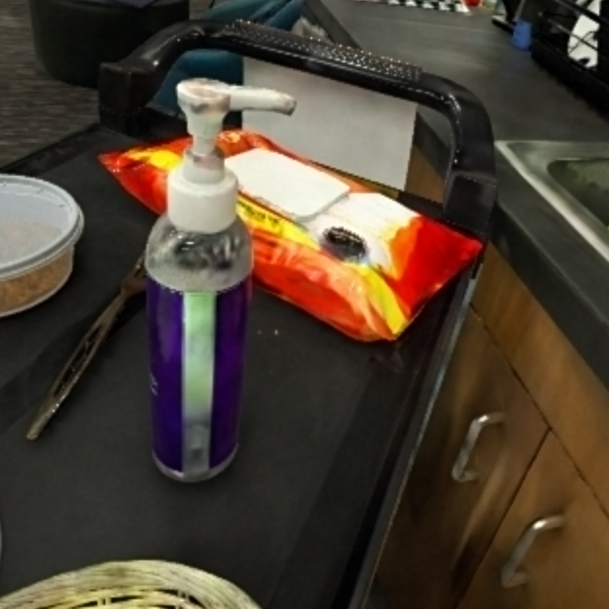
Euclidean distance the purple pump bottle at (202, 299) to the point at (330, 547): 15 cm
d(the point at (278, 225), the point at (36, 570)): 25 cm
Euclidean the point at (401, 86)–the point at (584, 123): 33 cm
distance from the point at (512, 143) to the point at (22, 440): 54 cm
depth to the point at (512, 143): 61 cm
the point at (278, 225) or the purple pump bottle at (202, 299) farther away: The point at (278, 225)
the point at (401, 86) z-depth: 54 cm
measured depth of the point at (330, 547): 31 cm
